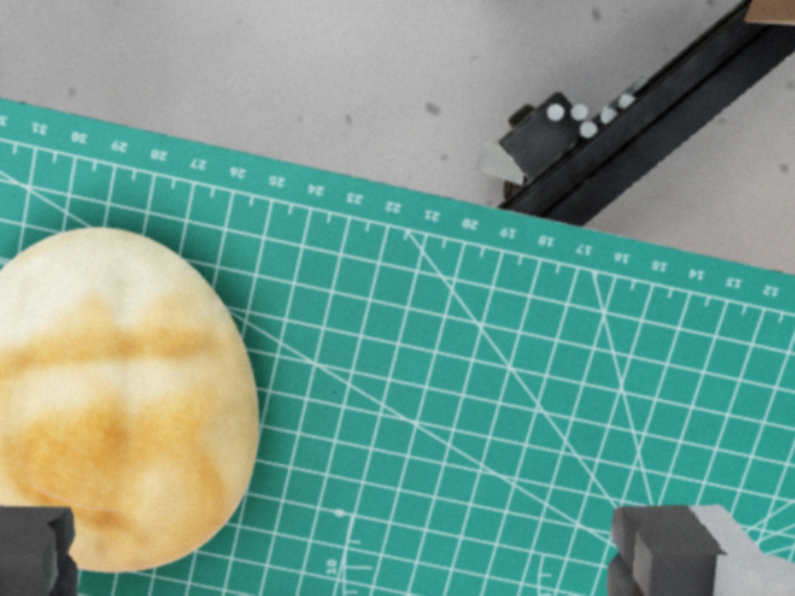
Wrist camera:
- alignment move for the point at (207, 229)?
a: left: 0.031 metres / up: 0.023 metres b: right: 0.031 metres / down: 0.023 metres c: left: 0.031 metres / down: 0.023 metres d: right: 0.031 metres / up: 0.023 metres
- a
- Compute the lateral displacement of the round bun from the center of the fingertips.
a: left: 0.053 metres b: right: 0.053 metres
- a
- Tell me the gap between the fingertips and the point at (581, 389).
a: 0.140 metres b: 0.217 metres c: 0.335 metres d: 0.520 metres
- a
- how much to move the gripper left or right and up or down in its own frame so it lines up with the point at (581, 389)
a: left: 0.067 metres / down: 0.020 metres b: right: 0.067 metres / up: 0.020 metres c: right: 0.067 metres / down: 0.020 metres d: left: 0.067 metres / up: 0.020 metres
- c
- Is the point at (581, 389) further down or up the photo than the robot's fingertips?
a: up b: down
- a
